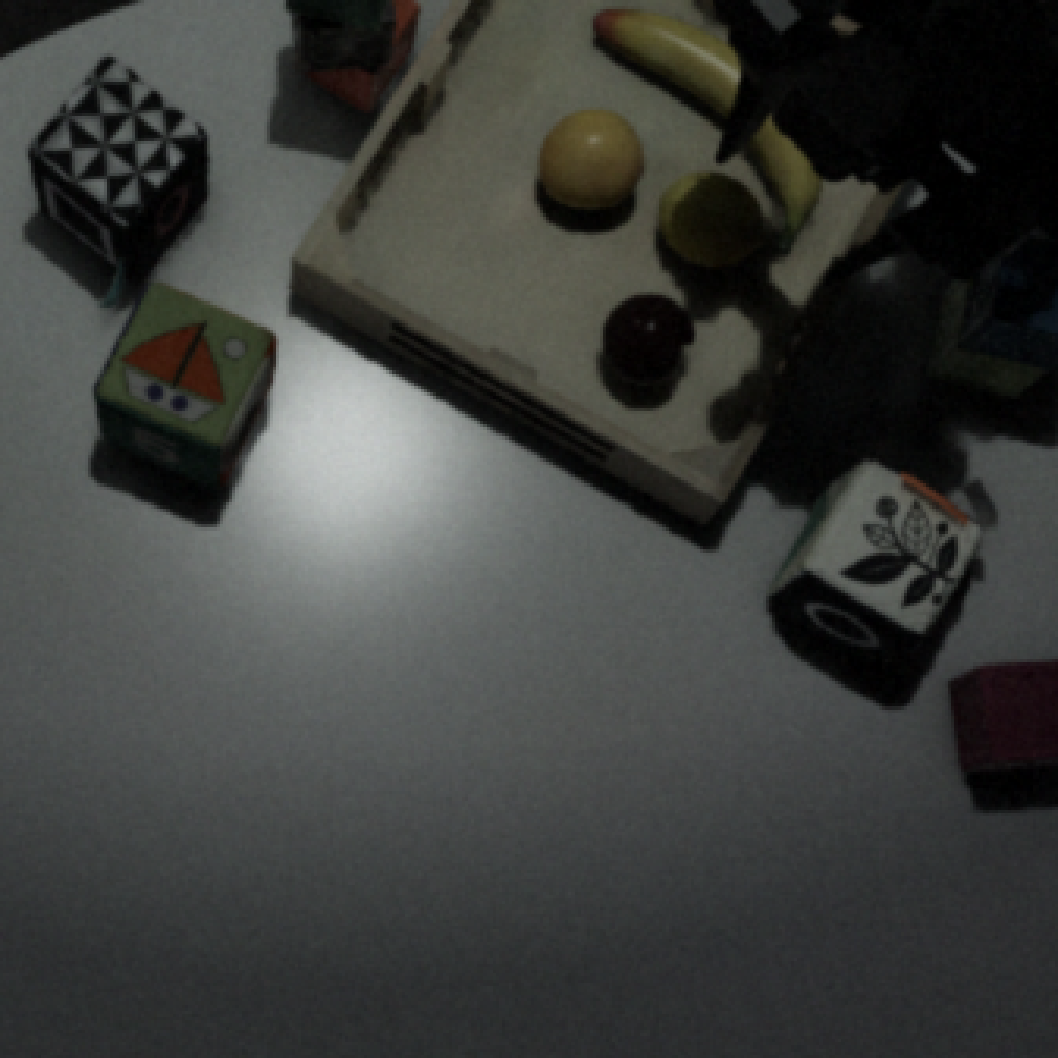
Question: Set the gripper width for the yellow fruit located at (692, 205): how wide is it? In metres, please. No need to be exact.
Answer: 0.06 m.

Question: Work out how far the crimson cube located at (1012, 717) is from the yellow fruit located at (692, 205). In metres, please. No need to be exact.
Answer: 0.34 m.

